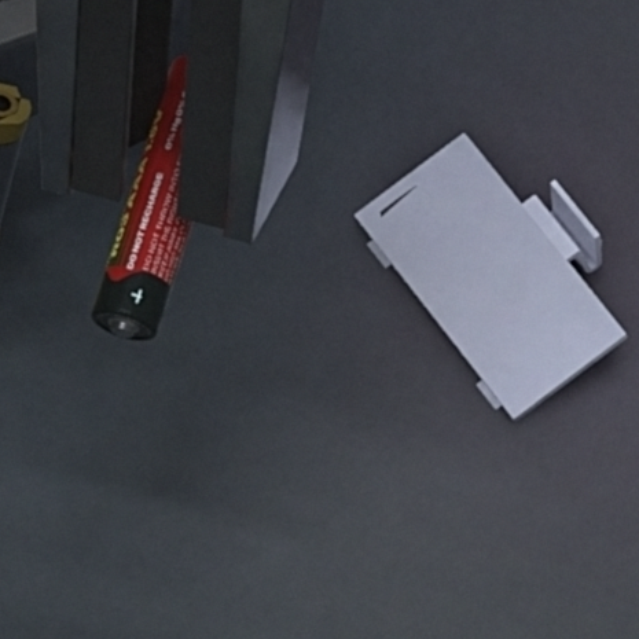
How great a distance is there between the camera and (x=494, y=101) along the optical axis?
0.906m

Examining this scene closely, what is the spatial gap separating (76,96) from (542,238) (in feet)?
0.434

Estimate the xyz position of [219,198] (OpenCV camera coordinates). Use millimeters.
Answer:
(-15, -18, 774)

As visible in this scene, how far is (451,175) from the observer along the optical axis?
89.0cm

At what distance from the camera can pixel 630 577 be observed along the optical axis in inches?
33.51

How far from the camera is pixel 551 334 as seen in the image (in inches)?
34.32

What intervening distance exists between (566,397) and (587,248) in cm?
2.8

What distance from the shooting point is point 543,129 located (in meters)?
0.902

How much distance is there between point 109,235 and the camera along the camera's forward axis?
35.22 inches

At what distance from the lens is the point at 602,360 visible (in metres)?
0.875

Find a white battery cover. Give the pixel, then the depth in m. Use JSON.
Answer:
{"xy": [476, 270], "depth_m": 0.881}

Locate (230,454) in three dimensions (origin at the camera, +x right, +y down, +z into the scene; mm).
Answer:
(-15, 22, 869)

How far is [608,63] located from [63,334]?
0.107 meters

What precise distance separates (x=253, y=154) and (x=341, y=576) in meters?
0.111

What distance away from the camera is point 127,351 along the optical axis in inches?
34.70
